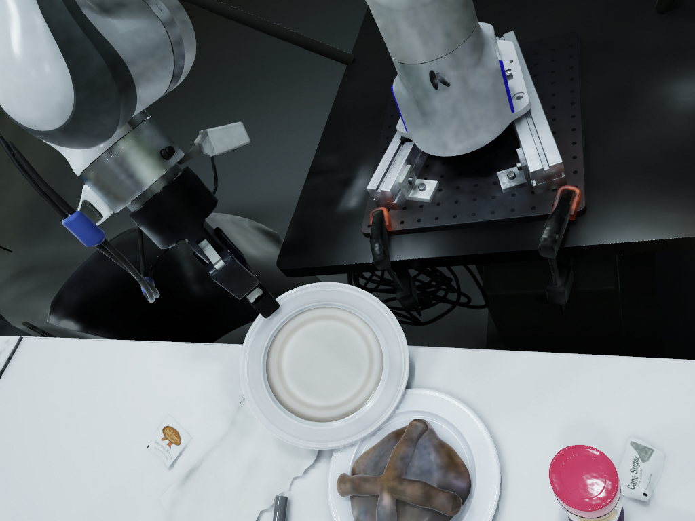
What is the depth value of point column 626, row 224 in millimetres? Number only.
652
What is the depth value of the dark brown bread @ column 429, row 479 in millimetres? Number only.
555
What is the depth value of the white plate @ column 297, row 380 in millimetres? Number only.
623
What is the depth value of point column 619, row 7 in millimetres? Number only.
860
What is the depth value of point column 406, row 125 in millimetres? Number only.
771
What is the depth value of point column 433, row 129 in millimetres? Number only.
722
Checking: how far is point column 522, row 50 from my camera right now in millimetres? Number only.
878
